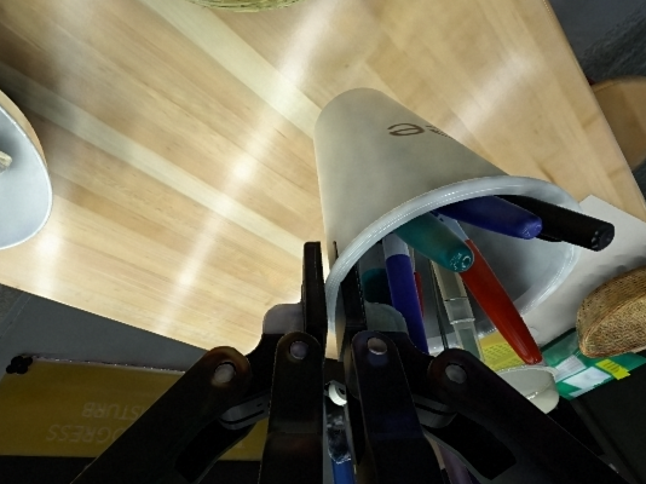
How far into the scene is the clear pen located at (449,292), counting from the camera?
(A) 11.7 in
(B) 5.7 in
B
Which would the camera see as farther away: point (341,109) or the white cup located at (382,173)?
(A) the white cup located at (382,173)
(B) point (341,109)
B
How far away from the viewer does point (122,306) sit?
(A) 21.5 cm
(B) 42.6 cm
B
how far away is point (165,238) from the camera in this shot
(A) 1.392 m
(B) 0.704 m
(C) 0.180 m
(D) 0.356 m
D
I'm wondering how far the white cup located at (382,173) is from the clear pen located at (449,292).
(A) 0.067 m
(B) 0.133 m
A
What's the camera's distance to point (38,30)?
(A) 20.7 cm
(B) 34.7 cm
A
